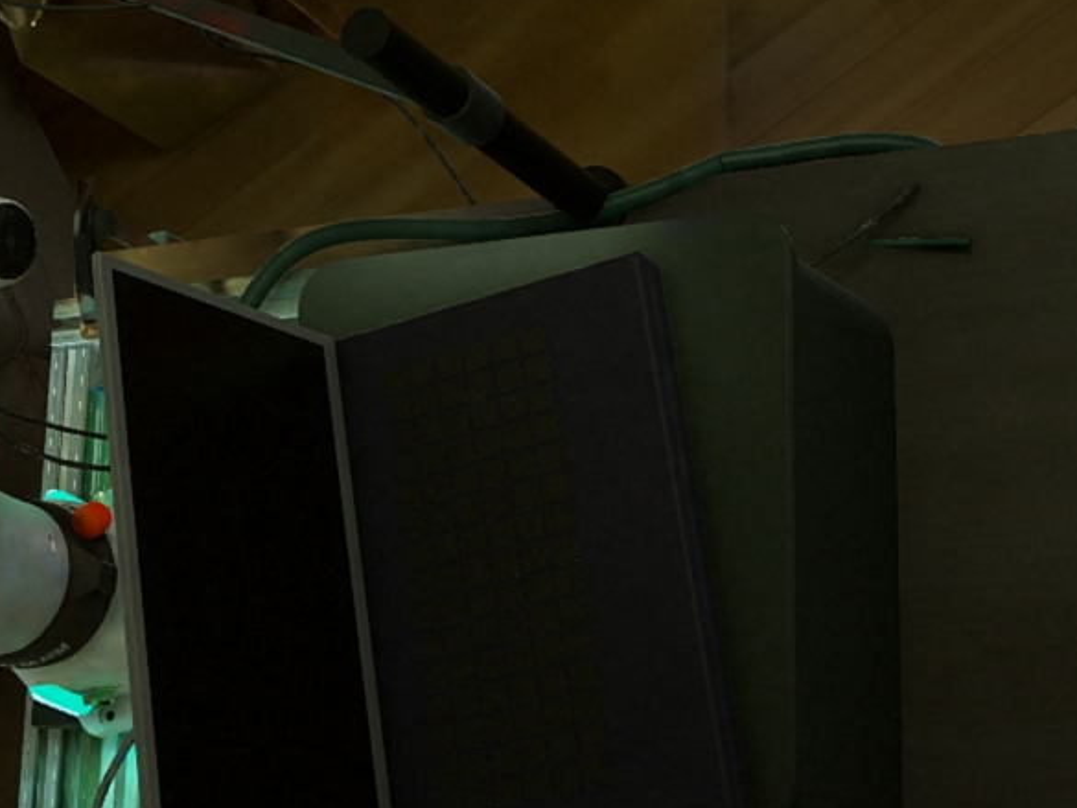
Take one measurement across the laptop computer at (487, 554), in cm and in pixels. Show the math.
Physical size ≈ 36.2 cm
Edge pixels: (121, 587), (704, 536)
Size in the image = √((704 − 121)² + (587 − 536)²) = 585 px
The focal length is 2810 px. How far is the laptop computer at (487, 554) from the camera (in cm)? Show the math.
Distance = focal length × physical size ÷ size in the image = 2810 × 36.2 ÷ 585 = 173.9 cm
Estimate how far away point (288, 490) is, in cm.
176.4
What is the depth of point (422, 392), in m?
1.825
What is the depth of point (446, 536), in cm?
178.7
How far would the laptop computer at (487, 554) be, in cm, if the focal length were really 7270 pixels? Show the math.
Distance = focal length × physical size ÷ size in the image = 7270 × 36.2 ÷ 585 = 449.9 cm
